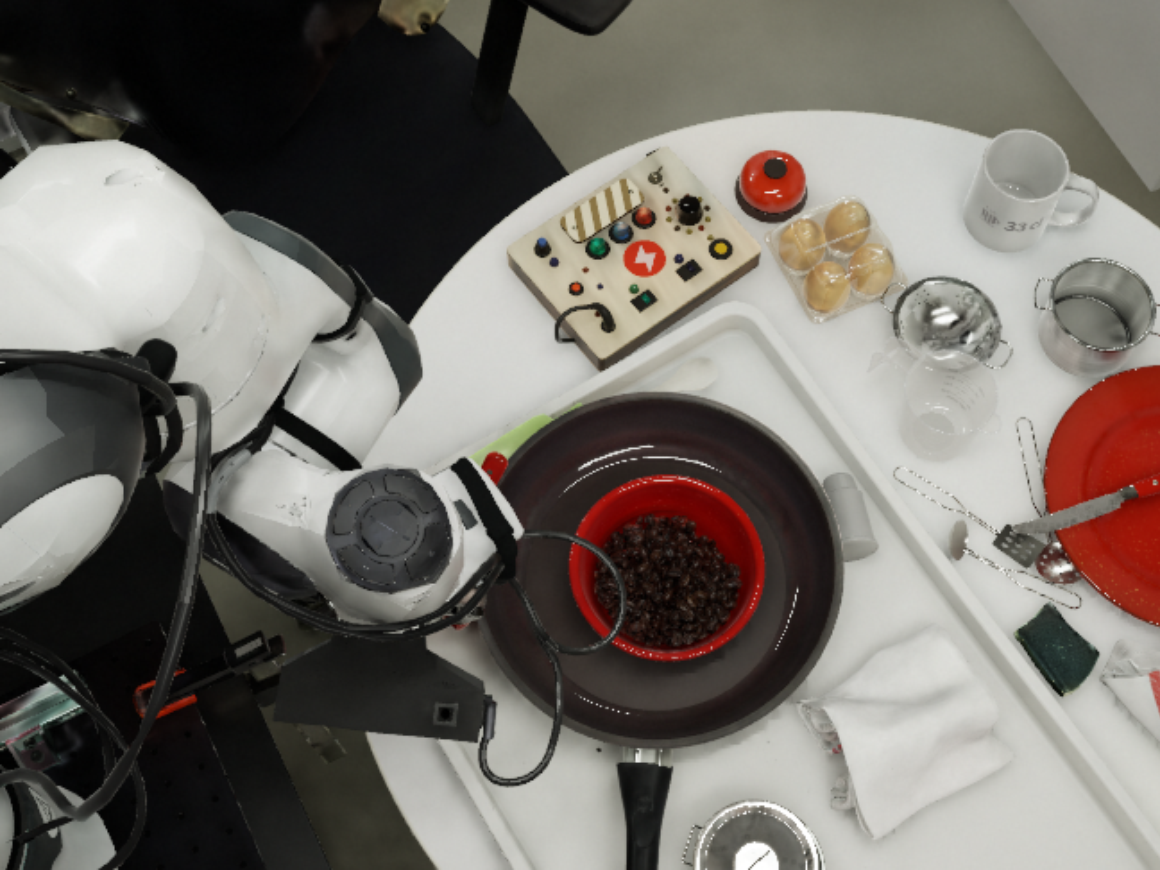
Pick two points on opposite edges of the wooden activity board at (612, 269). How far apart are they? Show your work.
Physical size ≈ 19.8 cm
Opposite edges: (549, 313), (716, 198)
Size in pixels = sqrt((716 - 549)^2 + (313 - 198)^2) = 203 px
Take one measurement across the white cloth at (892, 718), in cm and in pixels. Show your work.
Physical size ≈ 12.3 cm
Opposite edges: (862, 666), (939, 798)
Size in pixels = sqrt((939 - 862)^2 + (798 - 666)^2) = 153 px
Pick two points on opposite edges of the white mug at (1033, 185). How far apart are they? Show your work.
Physical size ≈ 12.0 cm
Opposite edges: (975, 241), (1065, 155)
Size in pixels = sqrt((1065 - 975)^2 + (241 - 155)^2) = 124 px
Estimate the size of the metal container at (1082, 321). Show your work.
Physical size ≈ 11.1 cm
Opposite edges: (1043, 350), (1141, 277)
Size in pixels = sqrt((1141 - 1043)^2 + (350 - 277)^2) = 122 px
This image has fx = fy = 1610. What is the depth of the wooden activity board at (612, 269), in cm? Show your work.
Distance = focal length * physical size / size in pixels = 1610 * 19.8 / 203 = 157.0 cm
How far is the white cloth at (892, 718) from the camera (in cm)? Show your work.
Distance = focal length * physical size / size in pixels = 1610 * 12.3 / 153 = 129.4 cm
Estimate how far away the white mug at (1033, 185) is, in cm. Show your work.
Distance = focal length * physical size / size in pixels = 1610 * 12.0 / 124 = 155.8 cm
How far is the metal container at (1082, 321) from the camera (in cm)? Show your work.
Distance = focal length * physical size / size in pixels = 1610 * 11.1 / 122 = 146.5 cm
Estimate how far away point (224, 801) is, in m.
1.145
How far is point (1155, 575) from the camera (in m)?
1.425
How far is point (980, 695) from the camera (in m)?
1.311
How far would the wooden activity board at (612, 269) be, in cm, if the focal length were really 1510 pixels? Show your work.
Distance = focal length * physical size / size in pixels = 1510 * 19.8 / 203 = 147.3 cm
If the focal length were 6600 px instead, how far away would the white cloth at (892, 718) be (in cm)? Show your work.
Distance = focal length * physical size / size in pixels = 6600 * 12.3 / 153 = 530.6 cm
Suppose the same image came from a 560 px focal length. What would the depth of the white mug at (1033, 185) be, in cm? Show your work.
Distance = focal length * physical size / size in pixels = 560 * 12.0 / 124 = 54.2 cm
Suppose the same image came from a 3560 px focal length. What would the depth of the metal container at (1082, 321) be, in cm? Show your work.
Distance = focal length * physical size / size in pixels = 3560 * 11.1 / 122 = 323.9 cm
